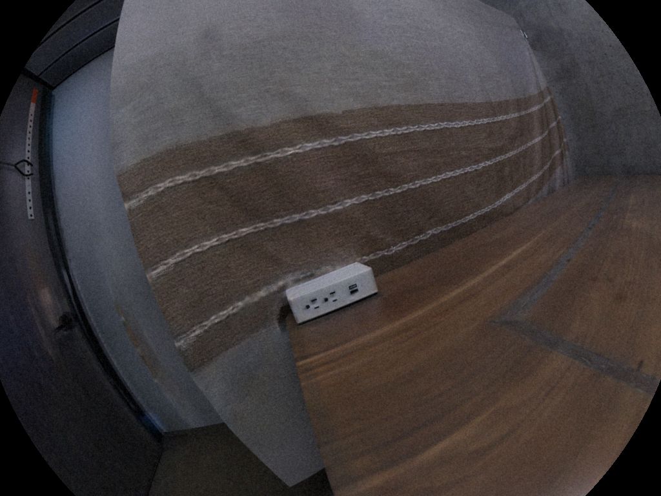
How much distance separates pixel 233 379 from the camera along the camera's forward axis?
0.35m

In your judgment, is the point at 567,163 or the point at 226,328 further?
the point at 567,163

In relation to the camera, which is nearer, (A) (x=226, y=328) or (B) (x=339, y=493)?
(B) (x=339, y=493)

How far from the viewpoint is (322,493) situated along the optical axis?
2.084 feet

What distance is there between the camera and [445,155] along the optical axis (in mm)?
457

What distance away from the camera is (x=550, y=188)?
2.146 ft

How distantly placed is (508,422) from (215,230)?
16.22 inches

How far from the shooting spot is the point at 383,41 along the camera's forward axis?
38.5cm

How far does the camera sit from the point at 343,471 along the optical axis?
118 millimetres

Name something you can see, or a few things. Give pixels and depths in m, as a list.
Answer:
- white power outlet box (341, 296): 0.372 m

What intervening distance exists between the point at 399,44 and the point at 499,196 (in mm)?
453

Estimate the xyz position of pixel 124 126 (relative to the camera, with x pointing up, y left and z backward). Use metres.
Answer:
(0.192, 0.328, -0.258)

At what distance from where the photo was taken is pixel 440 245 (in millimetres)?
498

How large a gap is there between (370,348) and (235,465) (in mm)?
1235

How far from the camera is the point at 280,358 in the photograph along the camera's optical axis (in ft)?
1.28

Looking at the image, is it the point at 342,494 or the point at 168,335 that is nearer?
the point at 342,494

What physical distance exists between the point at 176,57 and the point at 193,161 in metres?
0.21

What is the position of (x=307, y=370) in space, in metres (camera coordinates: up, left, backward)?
(-0.136, 0.025, -0.248)
